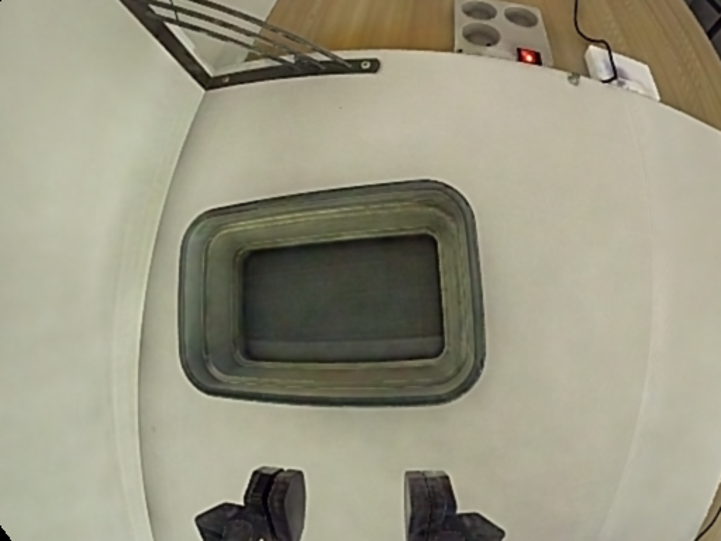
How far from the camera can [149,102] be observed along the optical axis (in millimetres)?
211

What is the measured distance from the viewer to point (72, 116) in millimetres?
141

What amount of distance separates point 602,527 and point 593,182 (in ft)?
0.944

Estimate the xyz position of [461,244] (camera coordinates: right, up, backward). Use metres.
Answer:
(0.053, 0.014, -0.160)

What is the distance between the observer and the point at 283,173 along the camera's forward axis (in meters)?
0.238

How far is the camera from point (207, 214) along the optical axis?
174 millimetres

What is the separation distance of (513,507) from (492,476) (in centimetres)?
3.7

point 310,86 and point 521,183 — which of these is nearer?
point 521,183

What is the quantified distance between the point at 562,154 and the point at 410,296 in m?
0.162

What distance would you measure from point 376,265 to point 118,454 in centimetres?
30.1

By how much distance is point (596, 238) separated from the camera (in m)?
0.184

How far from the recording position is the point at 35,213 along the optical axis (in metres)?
0.131

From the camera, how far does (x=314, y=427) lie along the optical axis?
20.4 cm

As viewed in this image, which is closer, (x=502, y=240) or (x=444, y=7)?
(x=502, y=240)

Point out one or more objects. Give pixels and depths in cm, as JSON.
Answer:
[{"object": "container", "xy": [376, 333], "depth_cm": 20.4}, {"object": "power strip", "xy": [503, 41], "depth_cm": 21.8}]

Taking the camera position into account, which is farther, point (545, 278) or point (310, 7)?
point (310, 7)

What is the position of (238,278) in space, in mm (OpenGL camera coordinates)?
(-88, -6, -218)

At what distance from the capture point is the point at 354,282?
0.211 metres
